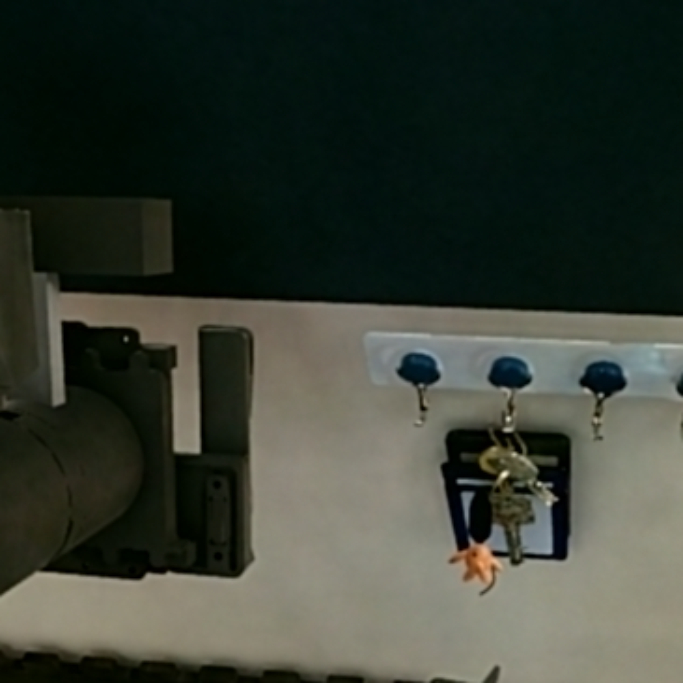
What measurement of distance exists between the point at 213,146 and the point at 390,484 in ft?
0.828

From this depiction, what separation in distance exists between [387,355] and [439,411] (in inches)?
2.02

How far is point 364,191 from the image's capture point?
1.256 ft

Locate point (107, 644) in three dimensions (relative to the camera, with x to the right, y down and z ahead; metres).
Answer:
(-0.222, 0.288, 0.873)

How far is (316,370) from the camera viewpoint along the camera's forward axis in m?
0.481

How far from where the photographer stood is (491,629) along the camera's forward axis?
0.696 m

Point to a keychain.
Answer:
(499, 487)

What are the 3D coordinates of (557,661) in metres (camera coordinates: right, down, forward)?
(0.172, 0.255, 0.722)

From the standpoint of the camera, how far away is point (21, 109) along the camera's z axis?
0.383 metres

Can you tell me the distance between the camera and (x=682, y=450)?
47.9 centimetres

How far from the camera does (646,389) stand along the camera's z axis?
1.456ft

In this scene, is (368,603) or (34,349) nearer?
(34,349)

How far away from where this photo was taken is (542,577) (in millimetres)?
615

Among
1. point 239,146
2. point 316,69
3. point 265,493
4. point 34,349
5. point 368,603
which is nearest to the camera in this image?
point 34,349

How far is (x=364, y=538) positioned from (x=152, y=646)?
0.344 metres

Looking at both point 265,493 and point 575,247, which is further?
point 265,493

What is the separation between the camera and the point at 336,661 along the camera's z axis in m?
0.805

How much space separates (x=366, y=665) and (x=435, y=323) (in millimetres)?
467
